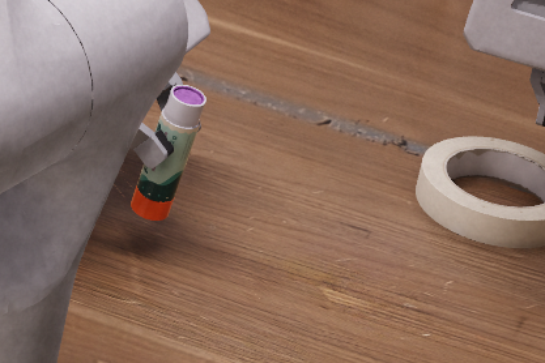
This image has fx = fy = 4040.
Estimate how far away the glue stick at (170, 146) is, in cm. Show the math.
Physical span: about 9.8 cm
Endpoints: (146, 219), (191, 86)
Span in the image = sqrt((191 - 146)^2 + (219 - 86)^2) = 140 px
Depth = focal length * physical span / span in the image = 4040 * 9.8 / 140 = 282.8 cm
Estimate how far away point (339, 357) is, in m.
2.653
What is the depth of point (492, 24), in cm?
278.2
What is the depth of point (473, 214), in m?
2.812
